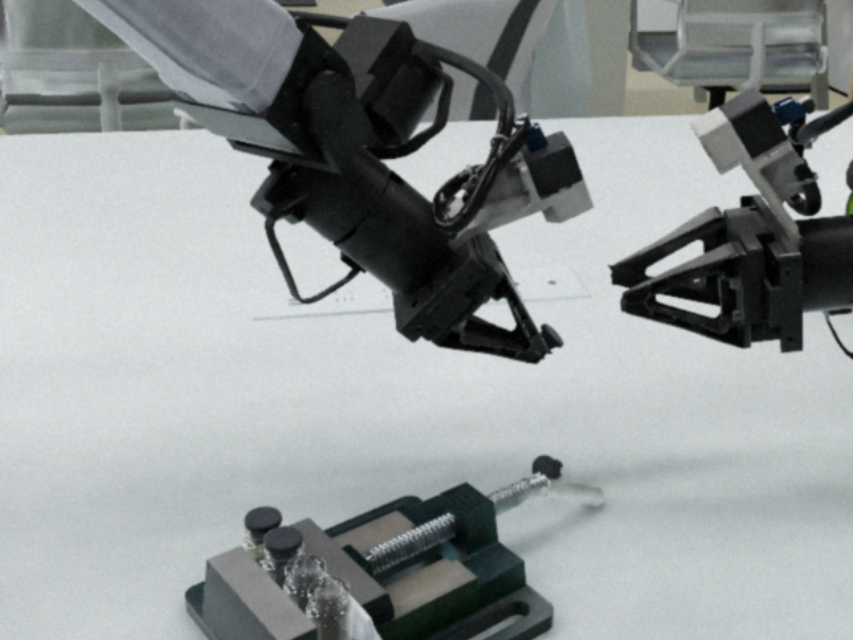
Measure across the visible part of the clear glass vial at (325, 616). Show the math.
Real size ≈ 2.1 cm
Opposite edges: (307, 616), (351, 616)
Apparent size = 351 - 307 = 44 px
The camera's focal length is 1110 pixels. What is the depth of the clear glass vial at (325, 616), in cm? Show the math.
Depth = focal length × real size / apparent size = 1110 × 2.1 / 44 = 53.0 cm
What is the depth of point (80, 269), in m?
1.023
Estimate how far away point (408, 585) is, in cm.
57.6
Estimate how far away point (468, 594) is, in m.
0.579
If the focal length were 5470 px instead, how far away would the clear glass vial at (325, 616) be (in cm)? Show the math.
Depth = focal length × real size / apparent size = 5470 × 2.1 / 44 = 261.1 cm
